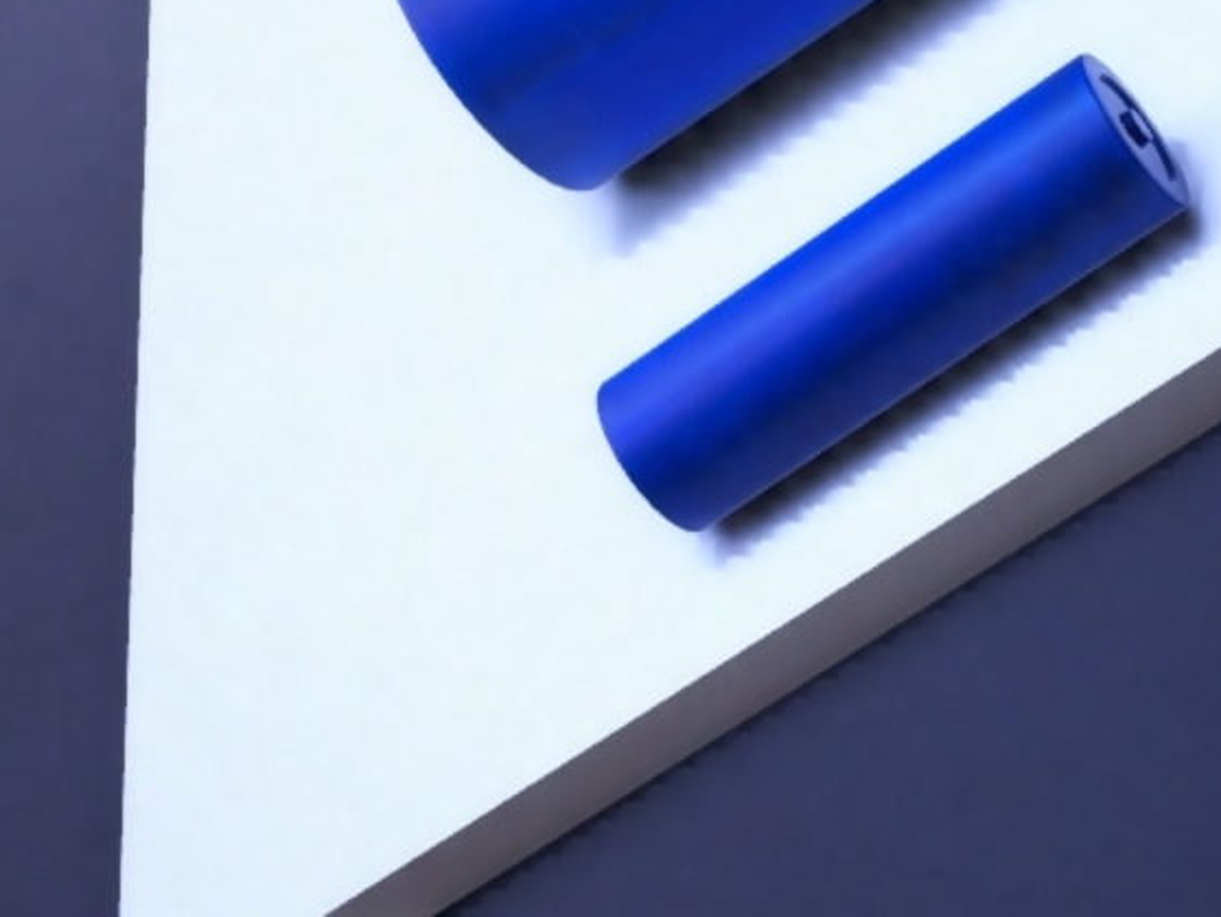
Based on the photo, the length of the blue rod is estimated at 51mm.
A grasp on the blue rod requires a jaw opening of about 14mm.
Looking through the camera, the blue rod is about 290mm away.
